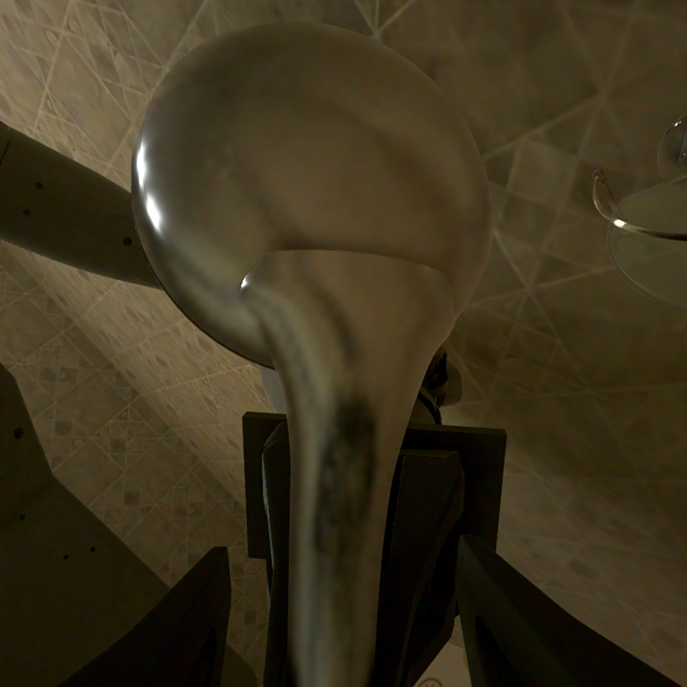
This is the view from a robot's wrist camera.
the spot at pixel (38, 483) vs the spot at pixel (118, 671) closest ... the spot at pixel (118, 671)
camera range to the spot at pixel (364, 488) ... 0.113 m
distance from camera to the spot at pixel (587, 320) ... 0.563 m
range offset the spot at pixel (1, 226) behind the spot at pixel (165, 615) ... 0.462 m
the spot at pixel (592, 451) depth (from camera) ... 0.683 m
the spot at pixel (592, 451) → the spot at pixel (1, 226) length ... 0.733 m
